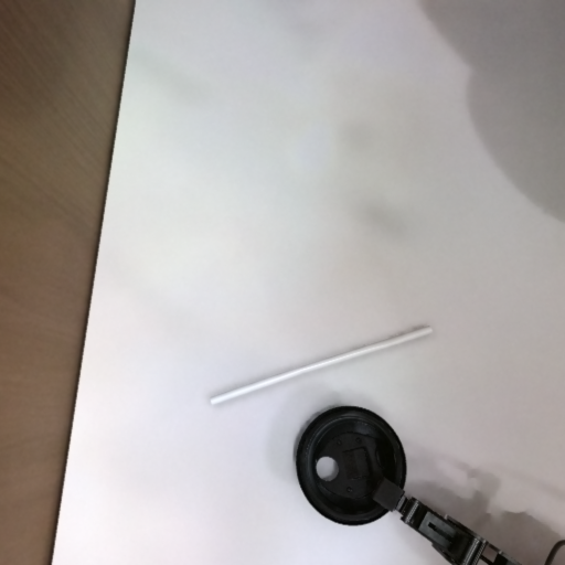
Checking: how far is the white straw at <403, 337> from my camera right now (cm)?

42.5

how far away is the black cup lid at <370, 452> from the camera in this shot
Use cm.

38.3

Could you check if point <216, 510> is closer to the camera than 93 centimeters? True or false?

true

